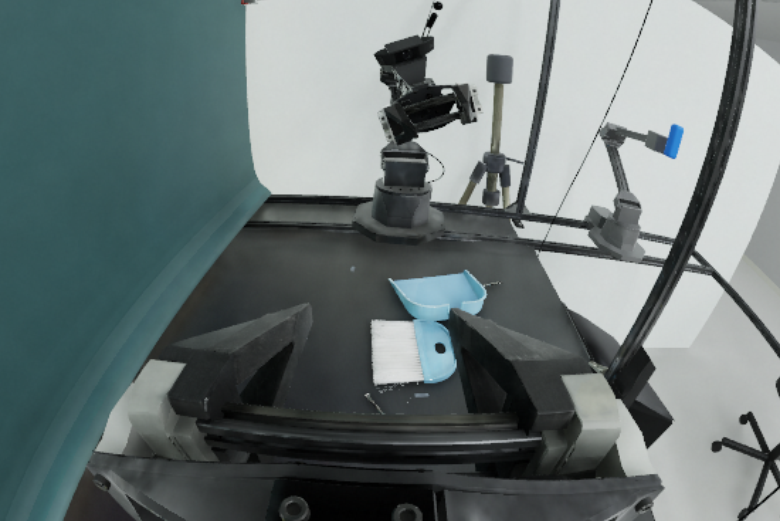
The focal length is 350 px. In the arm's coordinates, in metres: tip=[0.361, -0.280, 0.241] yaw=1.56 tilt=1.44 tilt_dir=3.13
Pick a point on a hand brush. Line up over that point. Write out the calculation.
Hand brush: pixel (411, 345)
Where the gripper would land: (374, 506)
Error right in the image ≈ 0.043 m
Error up in the image ≈ 0.236 m
Image right, in the arm's axes = (cos(yaw), sin(yaw)) = (cos(1.56), sin(1.56)) = (0.011, 1.000)
Image up, in the arm's axes = (-sin(yaw), cos(yaw)) = (-1.000, 0.011)
Move = error right · image right + error up · image up = 0.043 · (0.011, 1.000) + 0.236 · (-1.000, 0.011) = (-0.236, 0.046) m
New position = tip + move = (0.361, -0.280) + (-0.236, 0.046) = (0.125, -0.234) m
Length of the move = √((-0.236)² + 0.046²) = 0.240 m
Lined up to begin with (within 0.02 m)? 0.240 ≥ 0.02, so no
